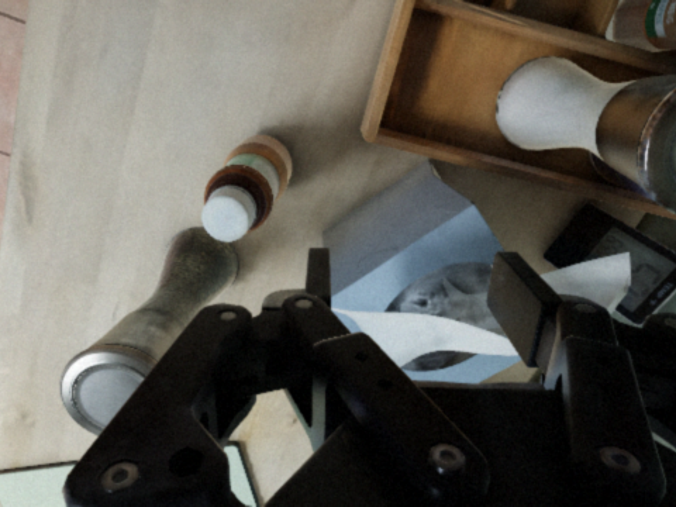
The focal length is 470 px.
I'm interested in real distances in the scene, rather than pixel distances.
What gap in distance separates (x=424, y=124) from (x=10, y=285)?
410 mm

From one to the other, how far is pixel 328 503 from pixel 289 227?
358 millimetres

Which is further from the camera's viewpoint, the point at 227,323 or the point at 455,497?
the point at 227,323

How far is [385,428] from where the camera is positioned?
0.251 ft

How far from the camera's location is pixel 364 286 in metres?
0.29

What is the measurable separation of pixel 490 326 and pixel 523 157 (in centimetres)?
16.4

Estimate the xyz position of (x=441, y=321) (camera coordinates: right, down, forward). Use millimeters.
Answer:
(47, 31, 216)

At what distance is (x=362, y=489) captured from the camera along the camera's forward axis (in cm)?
7.3

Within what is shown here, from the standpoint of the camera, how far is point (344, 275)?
12.32 inches

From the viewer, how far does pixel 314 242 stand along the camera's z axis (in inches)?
16.78

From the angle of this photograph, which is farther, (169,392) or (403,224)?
(403,224)

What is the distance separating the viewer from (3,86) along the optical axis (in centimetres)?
122.6

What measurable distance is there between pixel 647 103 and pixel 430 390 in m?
0.19

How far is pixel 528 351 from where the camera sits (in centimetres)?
13.8

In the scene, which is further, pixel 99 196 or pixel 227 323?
pixel 99 196

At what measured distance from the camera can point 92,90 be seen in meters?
0.37

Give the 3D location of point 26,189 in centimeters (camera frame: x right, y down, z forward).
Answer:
(-27.6, -5.7, 40.3)
